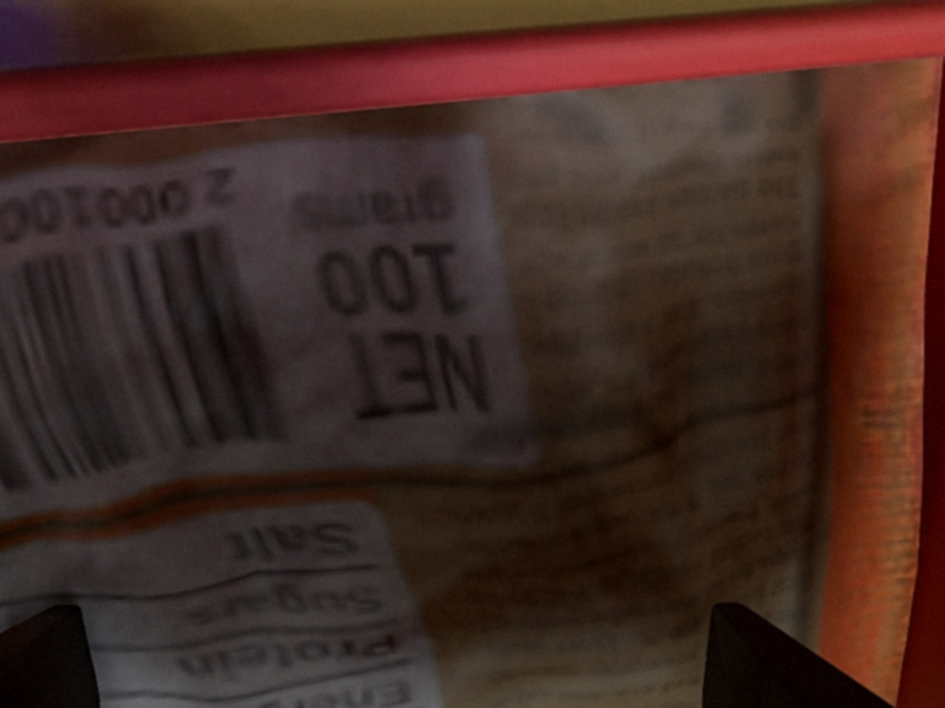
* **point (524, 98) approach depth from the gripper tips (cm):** 1.1
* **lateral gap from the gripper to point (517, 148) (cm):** right: 1.1
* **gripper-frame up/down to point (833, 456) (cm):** up: 1.4
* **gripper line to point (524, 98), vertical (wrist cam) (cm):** up: 5.5
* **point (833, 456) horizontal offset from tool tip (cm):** right: 4.7
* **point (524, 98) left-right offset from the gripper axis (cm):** right: 1.2
